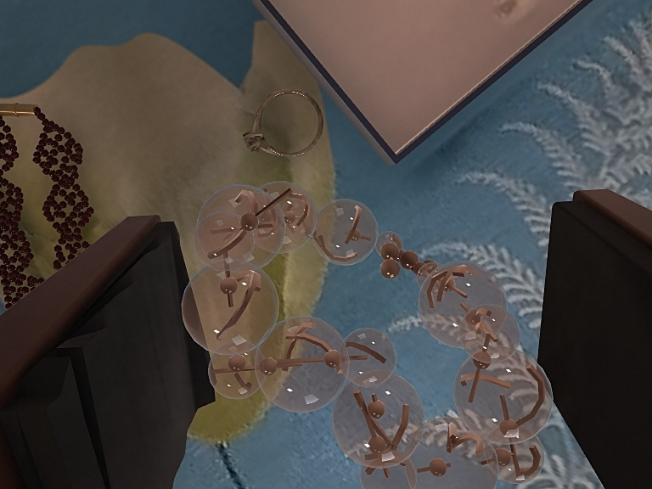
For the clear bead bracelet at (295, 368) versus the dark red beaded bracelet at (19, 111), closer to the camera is the clear bead bracelet.
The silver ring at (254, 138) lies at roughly 6.5 inches from the camera.
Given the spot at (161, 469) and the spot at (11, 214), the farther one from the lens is the spot at (11, 214).
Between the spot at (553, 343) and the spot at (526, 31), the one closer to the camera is the spot at (553, 343).
